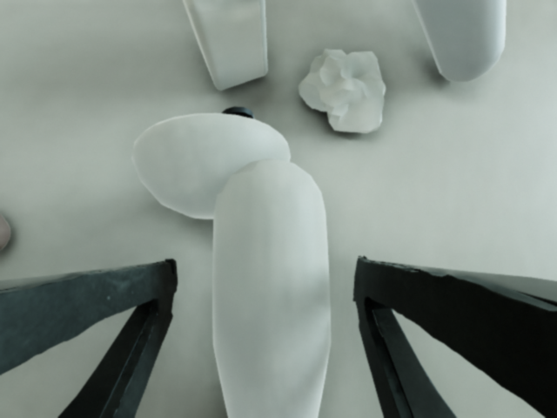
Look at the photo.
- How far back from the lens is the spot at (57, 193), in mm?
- Roughly 122 millimetres.
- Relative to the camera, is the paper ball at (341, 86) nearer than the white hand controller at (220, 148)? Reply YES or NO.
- NO.
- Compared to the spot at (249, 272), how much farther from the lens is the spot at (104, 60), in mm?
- Roughly 74 millimetres.
